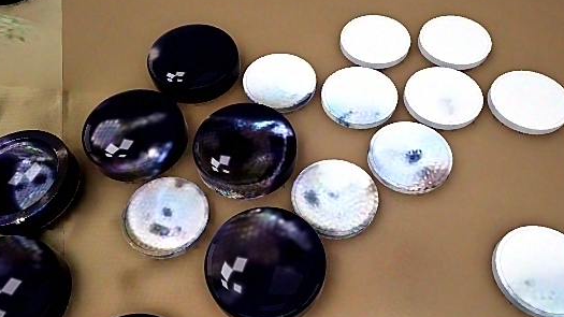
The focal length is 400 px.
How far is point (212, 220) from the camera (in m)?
0.231
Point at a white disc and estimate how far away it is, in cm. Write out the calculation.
Pixel: (184, 218)
Opposite edges: (125, 238), (206, 197)
Size in pixels = √((206 - 125)² + (238 - 197)²) = 91 px
Physical size ≈ 4.9 cm
Depth = focal length × physical size / size in pixels = 400 × 4.9 / 91 = 21.5 cm
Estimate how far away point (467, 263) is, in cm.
21.5
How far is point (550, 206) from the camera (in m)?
0.229
